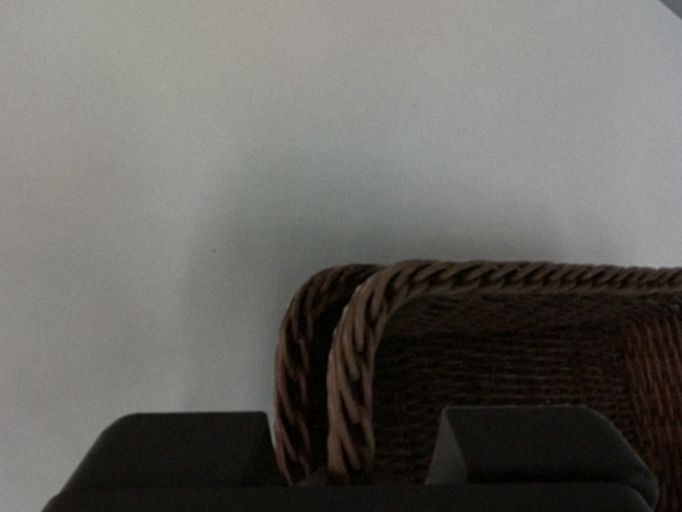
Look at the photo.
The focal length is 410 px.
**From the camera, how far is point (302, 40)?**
26.3cm

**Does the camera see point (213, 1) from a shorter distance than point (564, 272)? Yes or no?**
no

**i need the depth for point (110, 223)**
20.1cm

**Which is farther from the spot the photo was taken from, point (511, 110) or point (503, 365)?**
point (511, 110)

